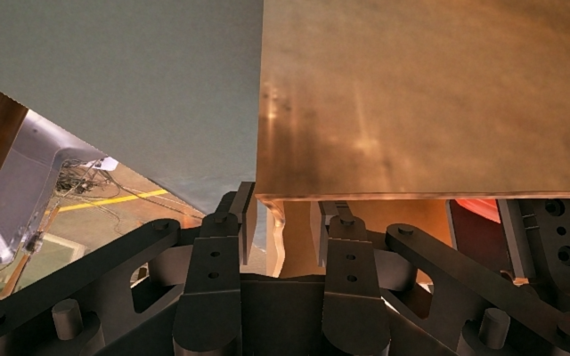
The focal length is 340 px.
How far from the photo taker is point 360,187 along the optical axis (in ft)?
0.343

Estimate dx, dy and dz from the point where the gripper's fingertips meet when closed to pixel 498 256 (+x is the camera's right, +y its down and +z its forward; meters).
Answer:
(0.101, 0.024, 0.005)

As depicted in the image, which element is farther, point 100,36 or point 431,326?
point 100,36

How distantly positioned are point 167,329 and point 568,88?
156mm

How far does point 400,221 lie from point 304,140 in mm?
153

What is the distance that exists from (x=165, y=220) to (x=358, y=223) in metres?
0.064

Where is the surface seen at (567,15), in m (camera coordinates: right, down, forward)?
(0.124, -0.071, 0.149)

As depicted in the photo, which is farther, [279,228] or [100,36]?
[100,36]

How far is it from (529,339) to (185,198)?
0.437 metres

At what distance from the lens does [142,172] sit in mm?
403

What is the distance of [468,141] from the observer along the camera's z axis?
113 mm

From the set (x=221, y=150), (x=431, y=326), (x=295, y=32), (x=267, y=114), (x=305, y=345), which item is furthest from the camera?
(x=221, y=150)

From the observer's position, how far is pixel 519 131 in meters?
0.116

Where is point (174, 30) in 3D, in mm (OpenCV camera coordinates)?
(-76, -101, 232)

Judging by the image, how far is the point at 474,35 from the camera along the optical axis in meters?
0.141

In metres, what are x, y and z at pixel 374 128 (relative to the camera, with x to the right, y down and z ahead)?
(0.031, -0.017, 0.116)

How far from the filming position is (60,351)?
0.238ft

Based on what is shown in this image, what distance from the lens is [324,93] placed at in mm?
124

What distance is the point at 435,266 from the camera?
9.3 centimetres

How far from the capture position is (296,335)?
70mm

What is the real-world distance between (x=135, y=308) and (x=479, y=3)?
0.600ft

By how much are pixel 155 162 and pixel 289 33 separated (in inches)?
11.35

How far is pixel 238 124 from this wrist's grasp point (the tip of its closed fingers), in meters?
0.185

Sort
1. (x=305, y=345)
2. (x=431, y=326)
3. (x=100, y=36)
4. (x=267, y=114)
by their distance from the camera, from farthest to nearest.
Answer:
(x=100, y=36) → (x=267, y=114) → (x=431, y=326) → (x=305, y=345)

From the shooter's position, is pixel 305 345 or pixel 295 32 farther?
pixel 295 32

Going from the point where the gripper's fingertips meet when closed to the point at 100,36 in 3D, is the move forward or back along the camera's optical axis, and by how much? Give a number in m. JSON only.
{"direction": "forward", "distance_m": 0.080}

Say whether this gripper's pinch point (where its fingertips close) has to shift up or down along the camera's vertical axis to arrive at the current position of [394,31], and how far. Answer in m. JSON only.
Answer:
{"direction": "up", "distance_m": 0.074}
